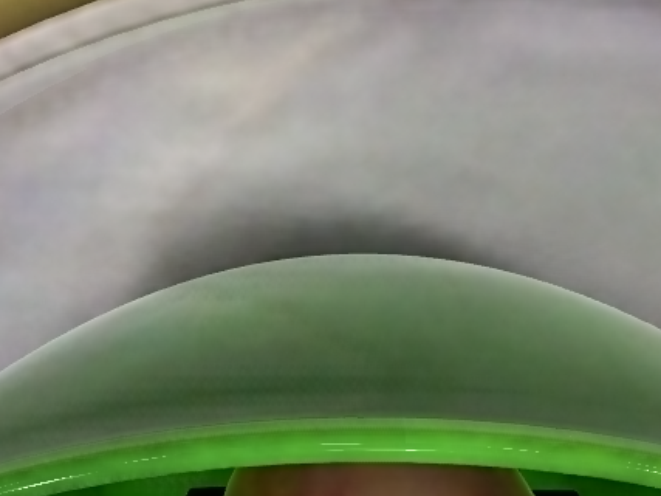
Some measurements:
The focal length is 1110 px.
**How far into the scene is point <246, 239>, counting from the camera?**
About 0.145 meters.

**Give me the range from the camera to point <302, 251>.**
About 0.146 meters.

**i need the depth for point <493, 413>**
About 0.076 meters.

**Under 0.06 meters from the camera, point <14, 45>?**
No.

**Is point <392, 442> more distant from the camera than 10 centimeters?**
No.

